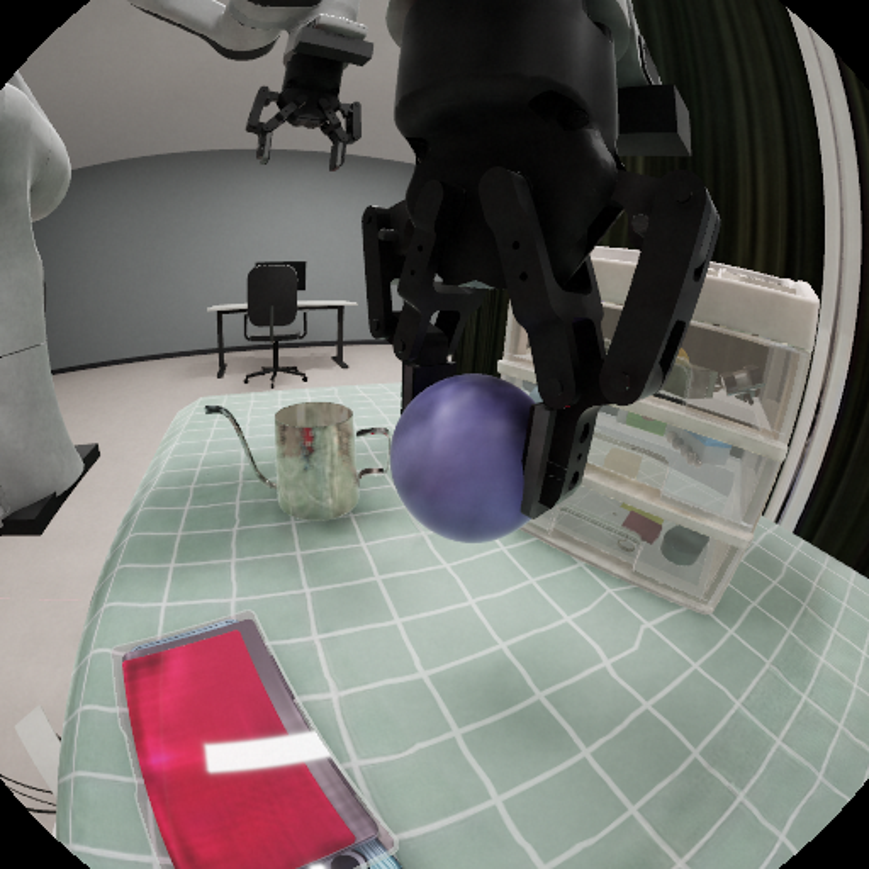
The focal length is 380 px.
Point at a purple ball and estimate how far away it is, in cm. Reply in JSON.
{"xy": [447, 437], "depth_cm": 11.4}
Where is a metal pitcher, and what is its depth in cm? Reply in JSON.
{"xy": [319, 482], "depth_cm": 27.6}
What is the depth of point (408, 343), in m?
0.141
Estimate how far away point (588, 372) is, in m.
0.095
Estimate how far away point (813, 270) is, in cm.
37.0
